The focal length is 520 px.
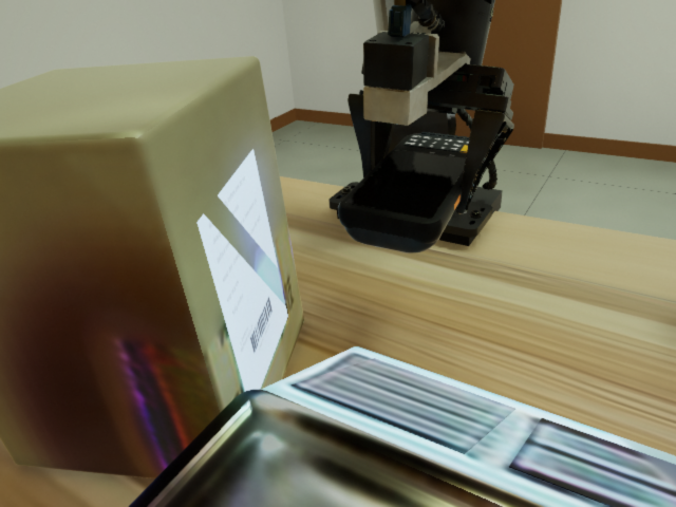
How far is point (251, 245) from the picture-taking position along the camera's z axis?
364 millimetres

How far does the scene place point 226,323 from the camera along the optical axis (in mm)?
322

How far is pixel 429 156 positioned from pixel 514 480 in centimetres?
25.2

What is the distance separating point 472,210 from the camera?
0.614 meters

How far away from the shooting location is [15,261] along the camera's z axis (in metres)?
0.279

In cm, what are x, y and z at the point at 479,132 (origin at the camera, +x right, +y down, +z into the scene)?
(9.5, -8.2, 35.2)

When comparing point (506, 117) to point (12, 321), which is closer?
point (12, 321)

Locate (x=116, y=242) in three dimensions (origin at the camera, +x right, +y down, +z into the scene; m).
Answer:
(-0.111, -0.006, 0.261)

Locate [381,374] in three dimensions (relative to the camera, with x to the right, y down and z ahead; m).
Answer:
(0.029, 0.081, 0.349)

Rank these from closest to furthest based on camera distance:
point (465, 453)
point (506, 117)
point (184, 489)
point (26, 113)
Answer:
point (184, 489) → point (465, 453) → point (26, 113) → point (506, 117)

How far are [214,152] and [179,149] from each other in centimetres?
4.4

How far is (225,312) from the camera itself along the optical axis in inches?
12.59

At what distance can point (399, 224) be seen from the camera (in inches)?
13.36

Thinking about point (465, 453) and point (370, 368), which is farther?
point (370, 368)

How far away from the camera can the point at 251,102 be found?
36.7 centimetres

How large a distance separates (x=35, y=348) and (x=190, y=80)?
0.615ft

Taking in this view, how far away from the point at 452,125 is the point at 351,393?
367 mm

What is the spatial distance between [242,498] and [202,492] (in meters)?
0.018

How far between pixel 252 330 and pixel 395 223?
0.125 meters

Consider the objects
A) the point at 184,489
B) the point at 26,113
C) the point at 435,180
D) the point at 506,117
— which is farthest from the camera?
the point at 435,180

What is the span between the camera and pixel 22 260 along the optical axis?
0.911 ft

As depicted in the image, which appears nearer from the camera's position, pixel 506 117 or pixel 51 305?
pixel 51 305

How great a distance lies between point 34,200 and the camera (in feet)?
0.838
